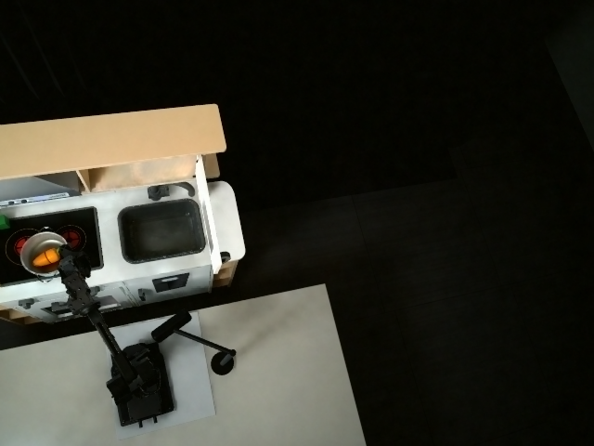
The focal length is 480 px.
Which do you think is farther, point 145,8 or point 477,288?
point 477,288

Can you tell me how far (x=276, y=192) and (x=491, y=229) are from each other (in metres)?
1.06

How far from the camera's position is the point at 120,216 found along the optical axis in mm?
1416

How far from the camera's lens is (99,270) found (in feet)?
4.47

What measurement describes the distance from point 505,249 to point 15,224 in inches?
80.15

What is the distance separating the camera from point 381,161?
2305 mm

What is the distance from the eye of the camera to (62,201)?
140.5 cm

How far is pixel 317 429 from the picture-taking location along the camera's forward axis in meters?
1.46

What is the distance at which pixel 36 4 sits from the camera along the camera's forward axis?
1636mm

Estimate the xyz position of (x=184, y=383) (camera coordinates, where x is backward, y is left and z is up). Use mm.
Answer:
(-1418, 337, -478)

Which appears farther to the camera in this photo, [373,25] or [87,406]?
[373,25]

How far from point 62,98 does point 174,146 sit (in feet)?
4.27

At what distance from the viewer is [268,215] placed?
2.11m

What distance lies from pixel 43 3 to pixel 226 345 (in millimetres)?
1347

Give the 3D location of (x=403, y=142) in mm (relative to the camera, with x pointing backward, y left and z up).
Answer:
(-2363, -529, 399)

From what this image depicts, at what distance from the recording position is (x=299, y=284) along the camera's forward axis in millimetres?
2035

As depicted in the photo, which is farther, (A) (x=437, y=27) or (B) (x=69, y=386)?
(A) (x=437, y=27)

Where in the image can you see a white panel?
(212,241)
